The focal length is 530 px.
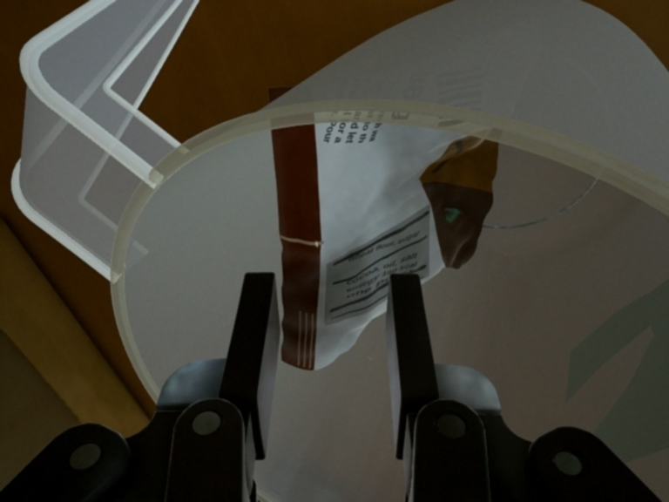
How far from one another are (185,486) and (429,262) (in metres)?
0.125

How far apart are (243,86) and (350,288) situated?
10.3 cm

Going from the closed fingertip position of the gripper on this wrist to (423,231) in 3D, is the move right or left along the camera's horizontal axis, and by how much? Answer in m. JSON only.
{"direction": "right", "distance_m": 0.032}

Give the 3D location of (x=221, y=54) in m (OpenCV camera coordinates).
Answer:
(-0.043, -0.076, 0.204)

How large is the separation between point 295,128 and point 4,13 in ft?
0.640

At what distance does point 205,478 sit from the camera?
0.083 m

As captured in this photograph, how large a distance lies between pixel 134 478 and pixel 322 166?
74 mm

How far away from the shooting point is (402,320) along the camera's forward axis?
11.4 cm

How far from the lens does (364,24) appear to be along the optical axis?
176 millimetres

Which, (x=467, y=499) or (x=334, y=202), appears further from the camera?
(x=334, y=202)

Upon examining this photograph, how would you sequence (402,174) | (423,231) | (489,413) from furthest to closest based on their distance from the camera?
(423,231), (402,174), (489,413)

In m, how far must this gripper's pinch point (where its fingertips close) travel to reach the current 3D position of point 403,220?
0.049

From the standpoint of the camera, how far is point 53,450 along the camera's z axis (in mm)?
86

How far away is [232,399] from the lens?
0.322ft

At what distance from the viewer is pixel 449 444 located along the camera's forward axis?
0.285ft

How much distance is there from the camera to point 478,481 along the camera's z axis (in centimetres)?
8.2

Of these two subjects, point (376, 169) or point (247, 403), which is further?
point (376, 169)

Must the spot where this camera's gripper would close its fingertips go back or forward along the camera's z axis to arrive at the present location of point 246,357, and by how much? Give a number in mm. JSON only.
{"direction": "back", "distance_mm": 29}

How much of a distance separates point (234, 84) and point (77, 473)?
0.163 m

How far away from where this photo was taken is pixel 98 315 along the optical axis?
0.379m

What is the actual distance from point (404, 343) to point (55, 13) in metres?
0.211

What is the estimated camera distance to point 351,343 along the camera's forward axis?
172 millimetres

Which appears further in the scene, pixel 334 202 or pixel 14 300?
pixel 14 300

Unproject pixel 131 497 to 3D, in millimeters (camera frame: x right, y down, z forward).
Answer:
(-33, 40, 86)

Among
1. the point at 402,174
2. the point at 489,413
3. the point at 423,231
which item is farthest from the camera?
the point at 423,231

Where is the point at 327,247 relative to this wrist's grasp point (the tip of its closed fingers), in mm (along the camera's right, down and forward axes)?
(-1, -14, 2)

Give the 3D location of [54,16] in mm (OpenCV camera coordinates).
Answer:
(-118, -99, 224)
